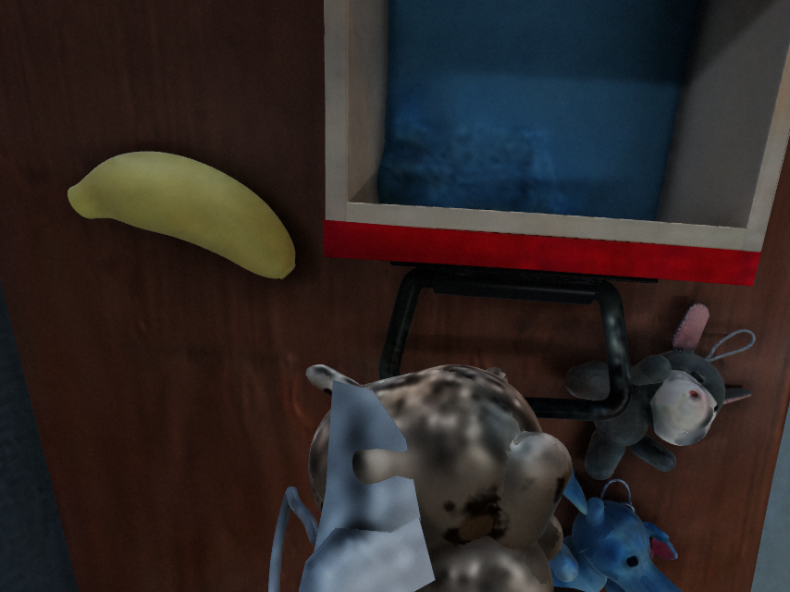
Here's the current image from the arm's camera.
- Estimate how far the plush leopard at pixel (434, 482) lies from the drawer at pixel (746, 121) in the physical scene.
- 12.1 cm
- What gripper opening do I need for the yellow banana?
- 3.2 cm
- what's the real distance the blue elephant plush toy at pixel (638, 587) to the yellow banana at pixel (191, 207)
- 24.9 cm
